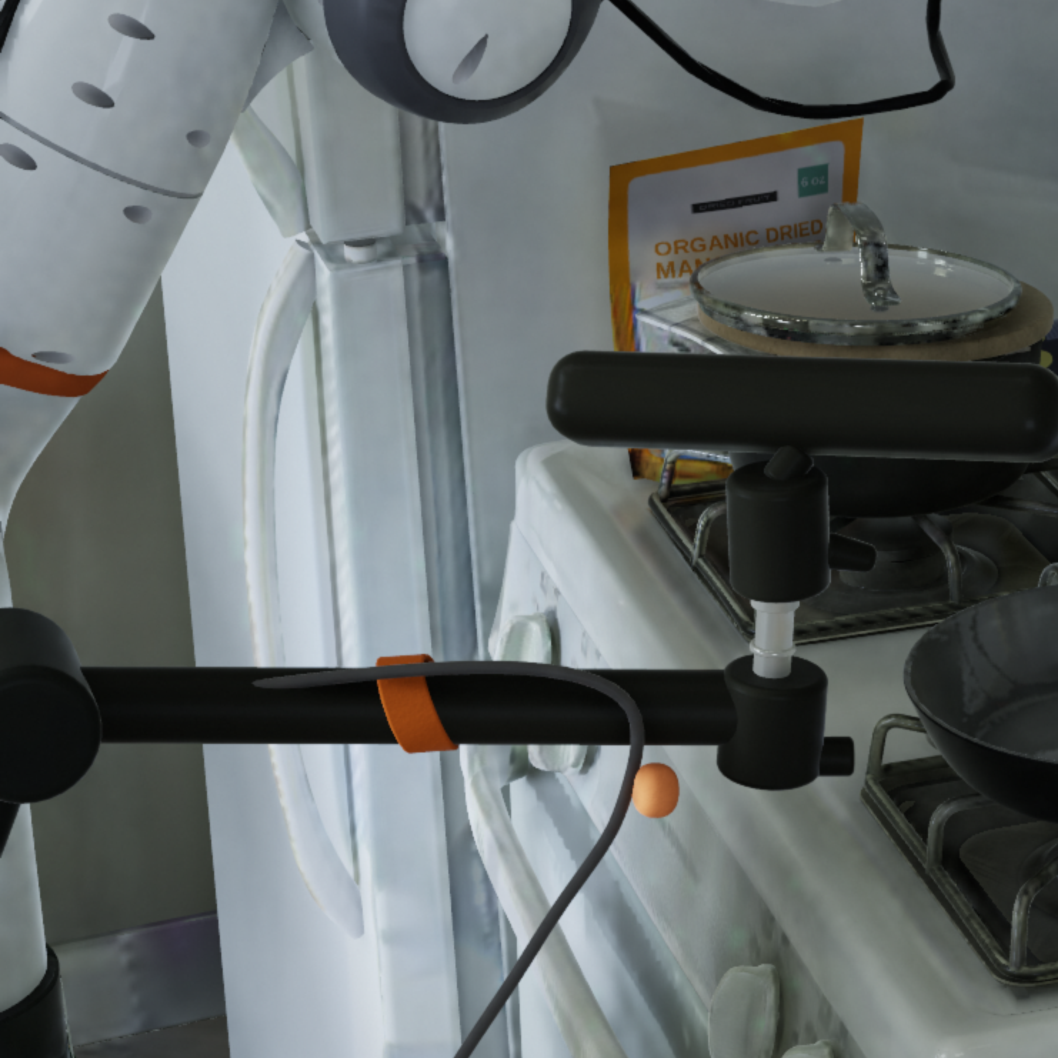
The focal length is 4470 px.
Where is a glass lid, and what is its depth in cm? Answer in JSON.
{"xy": [837, 269], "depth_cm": 226.7}
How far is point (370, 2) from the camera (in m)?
1.669
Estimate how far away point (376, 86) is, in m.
1.697
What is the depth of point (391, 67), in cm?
168.2
